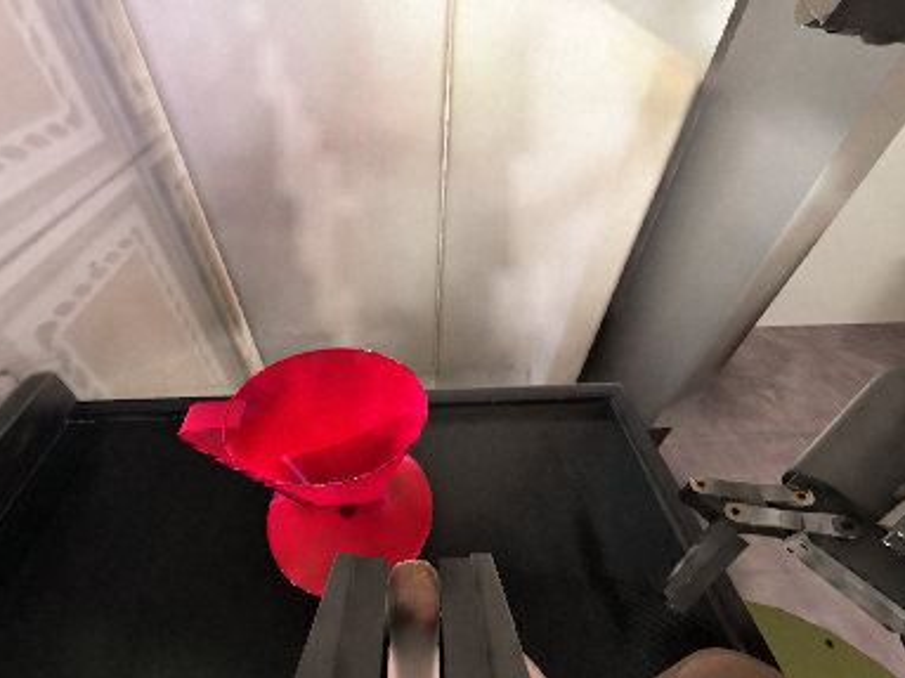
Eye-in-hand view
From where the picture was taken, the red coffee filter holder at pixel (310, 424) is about 28.7cm away.
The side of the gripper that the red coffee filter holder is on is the left.
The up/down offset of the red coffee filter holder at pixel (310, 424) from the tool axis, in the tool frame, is 5.9cm down.
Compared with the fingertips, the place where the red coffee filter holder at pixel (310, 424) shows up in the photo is higher.
